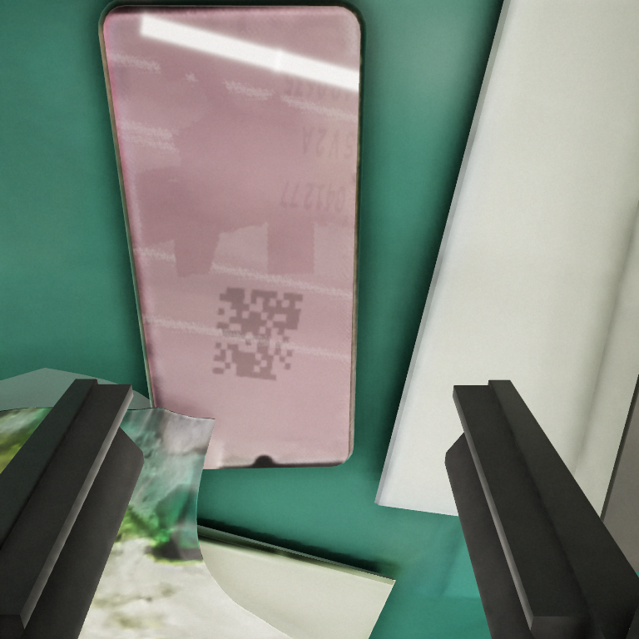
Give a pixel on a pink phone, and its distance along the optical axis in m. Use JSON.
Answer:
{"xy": [246, 103], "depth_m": 0.163}

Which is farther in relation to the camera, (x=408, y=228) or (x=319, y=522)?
(x=319, y=522)

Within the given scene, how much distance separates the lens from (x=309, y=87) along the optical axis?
6.35 inches

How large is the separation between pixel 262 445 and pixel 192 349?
0.139 feet

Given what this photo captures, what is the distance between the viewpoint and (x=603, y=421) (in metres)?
0.195

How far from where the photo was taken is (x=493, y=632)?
0.101 meters

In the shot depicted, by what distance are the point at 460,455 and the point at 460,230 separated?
0.071 metres

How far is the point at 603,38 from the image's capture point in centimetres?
15.6

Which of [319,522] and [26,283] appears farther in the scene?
[319,522]

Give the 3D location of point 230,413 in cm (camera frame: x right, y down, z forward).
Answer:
(-2.9, 3.1, 20.5)

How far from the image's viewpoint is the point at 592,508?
0.098 metres

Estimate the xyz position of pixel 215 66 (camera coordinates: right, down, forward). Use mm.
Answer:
(-26, -64, 158)

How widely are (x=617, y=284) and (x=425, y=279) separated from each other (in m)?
0.057

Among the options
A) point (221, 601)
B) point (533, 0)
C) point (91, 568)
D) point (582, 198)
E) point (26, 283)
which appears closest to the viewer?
point (91, 568)

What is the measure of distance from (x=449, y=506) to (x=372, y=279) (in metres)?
0.089

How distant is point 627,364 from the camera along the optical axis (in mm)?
180

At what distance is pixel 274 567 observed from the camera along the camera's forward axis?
0.803 ft

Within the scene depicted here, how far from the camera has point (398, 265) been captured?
0.635 ft
